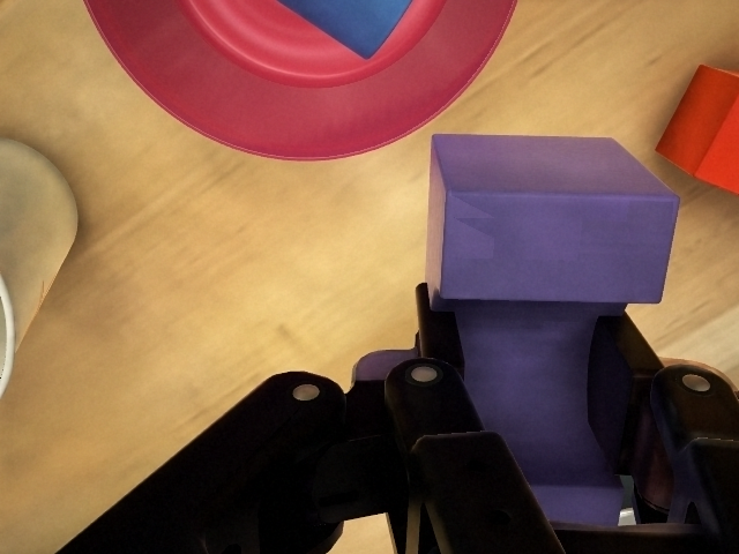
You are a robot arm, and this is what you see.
[request] How big is the depth gap between the surface at (368, 210) and the surface at (728, 423)?
[reply] By about 19.1 centimetres.
[request] What is the depth value of the surface at (422, 189)?
[reply] The camera is 30.0 centimetres from the surface at (422, 189).
[request] What's the camera's distance to the surface at (58, 314)?
[reply] I'd say 31.7 centimetres.
[request] Estimate the distance from the camera to the surface at (550, 247).
[reply] Roughly 12.5 centimetres.
[request] Estimate, in the real 3D scene, the distance from the surface at (661, 450) to the surface at (422, 189).
[reply] About 18.8 centimetres apart.
